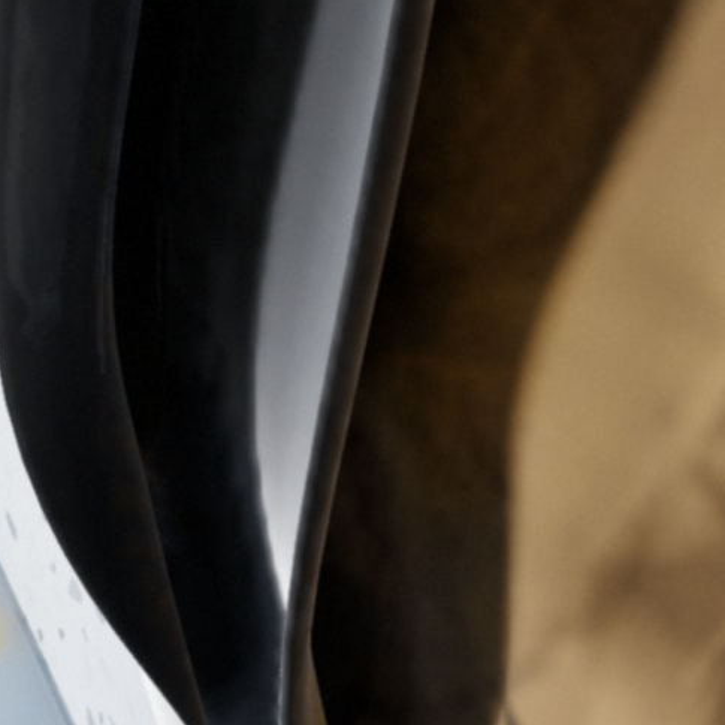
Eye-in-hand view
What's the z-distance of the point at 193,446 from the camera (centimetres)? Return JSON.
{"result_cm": 22.2}

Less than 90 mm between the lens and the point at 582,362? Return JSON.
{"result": false}

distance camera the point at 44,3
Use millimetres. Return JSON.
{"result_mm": 134}

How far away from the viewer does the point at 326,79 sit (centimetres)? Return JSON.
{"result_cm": 14.7}

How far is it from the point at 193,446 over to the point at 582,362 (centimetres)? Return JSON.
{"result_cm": 11.6}

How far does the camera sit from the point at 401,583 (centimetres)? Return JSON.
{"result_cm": 17.2}

